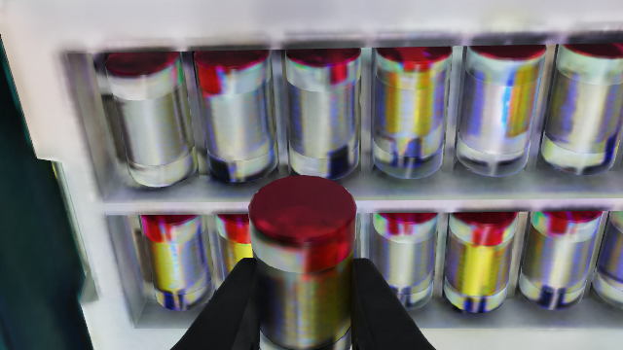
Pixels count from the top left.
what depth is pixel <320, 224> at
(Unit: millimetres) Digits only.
122

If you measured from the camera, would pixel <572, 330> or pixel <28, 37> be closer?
pixel <28, 37>

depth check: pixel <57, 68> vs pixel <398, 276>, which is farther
pixel <398, 276>

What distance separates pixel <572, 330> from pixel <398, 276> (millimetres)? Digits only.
56

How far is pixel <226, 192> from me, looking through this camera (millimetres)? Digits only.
198

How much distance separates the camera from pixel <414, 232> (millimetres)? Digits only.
201

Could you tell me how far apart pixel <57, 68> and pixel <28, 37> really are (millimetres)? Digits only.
9

